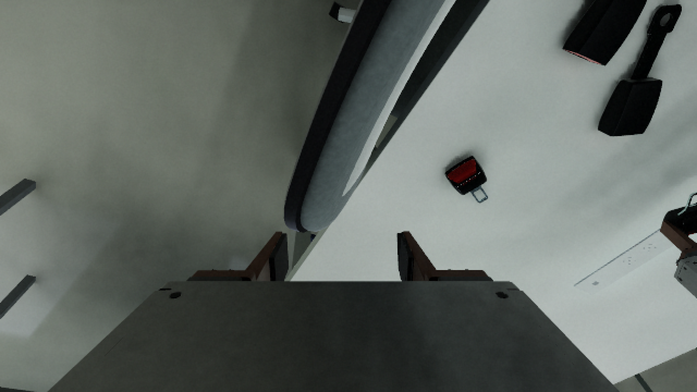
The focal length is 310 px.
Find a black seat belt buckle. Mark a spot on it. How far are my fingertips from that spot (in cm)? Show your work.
Where the fingertips would meet: at (342, 250), depth ≈ 20.4 cm
Black seat belt buckle: at (586, 38), depth ≈ 36.1 cm
Forward = object depth − fingertip depth = 36.1 − 20.4 = 15.7 cm
Right of the fingertips ≈ 28.0 cm
Down from the fingertips ≈ -21.9 cm
Straight-line distance = √(forward² + right² + down²) = √(15.7² + 28.0² + (-21.9)²) = 38.9 cm
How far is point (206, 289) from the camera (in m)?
0.122
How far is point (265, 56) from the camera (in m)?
1.064
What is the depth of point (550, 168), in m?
0.507
